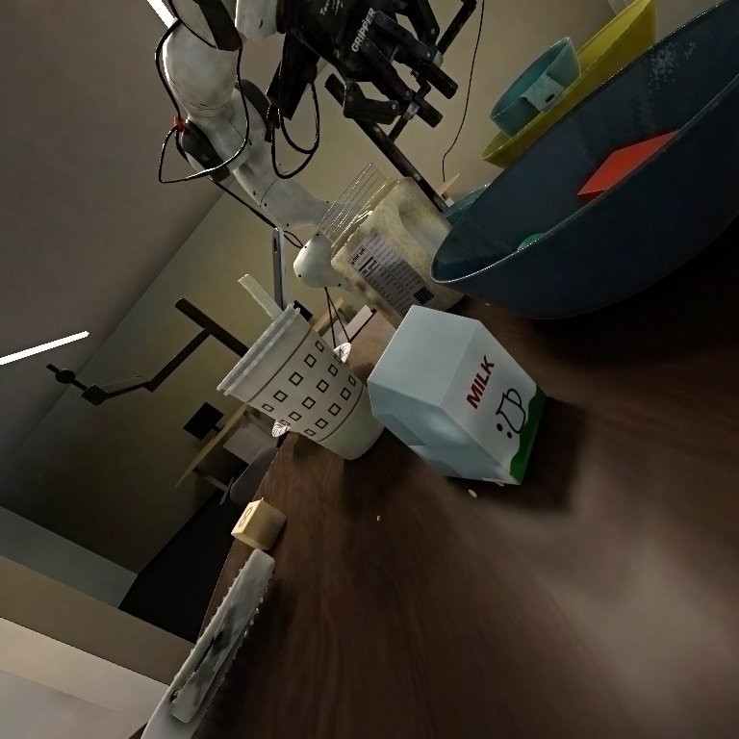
The spot at pixel (422, 729) and the patterned paper cup at (317, 378) are 7.2 in apart.
The nearer to the camera, of the spot at pixel (459, 610) and the patterned paper cup at (317, 378), is the spot at pixel (459, 610).
From the spot at pixel (459, 610) to the spot at pixel (395, 617) it is 1.4 in.
From the look of it, the spot at pixel (601, 634) is 3.7 in from the camera.
The picture puts the spot at pixel (276, 77) at a depth of 15.5 in.
As for the spot at pixel (228, 580) and the spot at pixel (422, 729), the farther away is the spot at pixel (228, 580).
From where the picture was taken, the spot at pixel (395, 617) is about 5.8 in away.
The estimated depth of the spot at pixel (182, 40) from the camera is 19.9 in.
